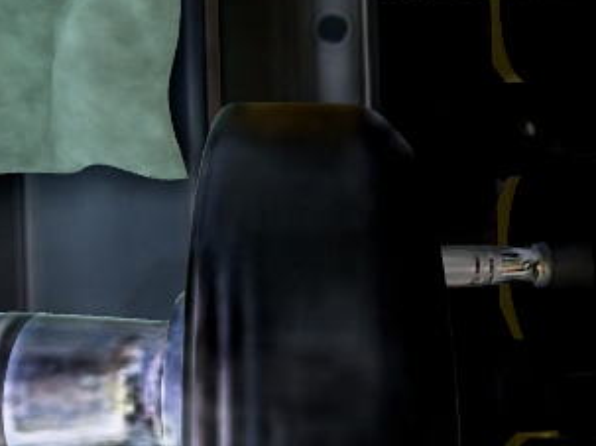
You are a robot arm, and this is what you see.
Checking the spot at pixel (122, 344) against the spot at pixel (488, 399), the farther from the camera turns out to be the spot at pixel (488, 399).
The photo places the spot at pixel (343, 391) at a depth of 78 millimetres.
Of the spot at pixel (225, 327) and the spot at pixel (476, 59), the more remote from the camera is the spot at pixel (476, 59).
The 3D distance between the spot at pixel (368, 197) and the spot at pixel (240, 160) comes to 20 millimetres.
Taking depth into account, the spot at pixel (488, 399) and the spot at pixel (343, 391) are 550 millimetres apart.
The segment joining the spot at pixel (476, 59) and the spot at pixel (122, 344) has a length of 523 millimetres.
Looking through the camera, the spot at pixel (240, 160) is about 95 millimetres away.
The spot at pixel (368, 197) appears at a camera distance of 89 millimetres.
